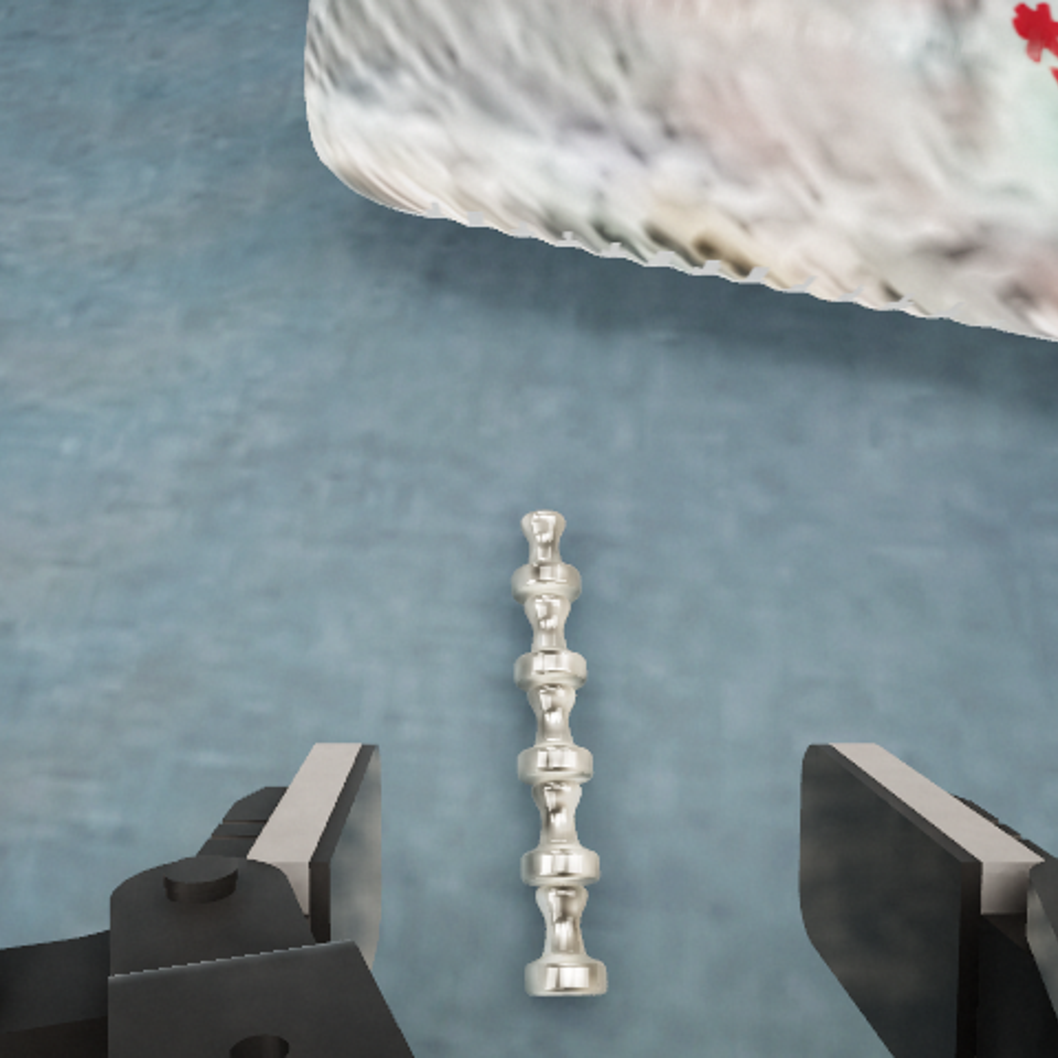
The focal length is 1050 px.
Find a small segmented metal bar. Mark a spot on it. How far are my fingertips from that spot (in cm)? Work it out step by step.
Where the fingertips would meet: pixel (595, 845), depth ≈ 11.4 cm
Small segmented metal bar: pixel (556, 589), depth ≈ 18.0 cm
Ahead = object depth - fingertip depth = 18.0 - 11.4 = 6.6 cm
Right of the fingertips ≈ 0.1 cm
Down from the fingertips ≈ -2.4 cm
Distance = √(ahead² + right² + down²) = √(6.6² + 0.1² + (-2.4)²) = 7.0 cm
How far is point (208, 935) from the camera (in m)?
0.066
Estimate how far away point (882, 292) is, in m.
0.191
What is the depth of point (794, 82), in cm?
16.8
